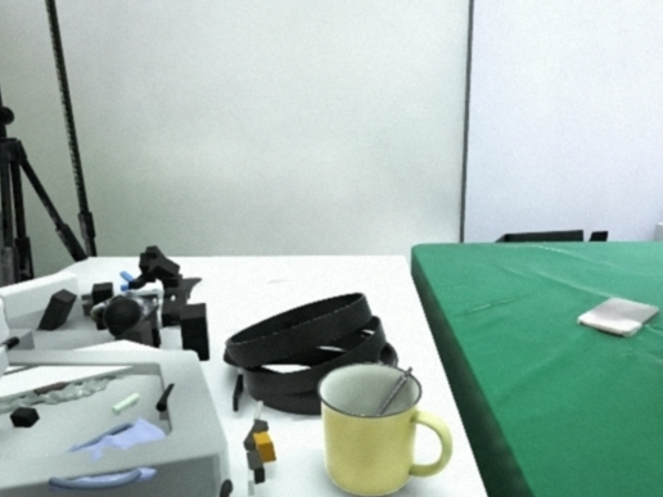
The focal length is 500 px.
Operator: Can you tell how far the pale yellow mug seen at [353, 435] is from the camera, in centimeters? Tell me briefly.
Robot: About 42 cm.
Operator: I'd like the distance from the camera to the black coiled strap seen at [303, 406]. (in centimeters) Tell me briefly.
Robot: About 57 cm from the camera.
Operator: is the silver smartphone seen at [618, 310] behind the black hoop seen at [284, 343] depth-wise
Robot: Yes
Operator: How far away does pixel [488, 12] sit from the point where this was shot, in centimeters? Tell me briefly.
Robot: 184 cm from the camera.
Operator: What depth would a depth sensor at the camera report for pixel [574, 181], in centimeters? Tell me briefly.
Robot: Roughly 204 cm.
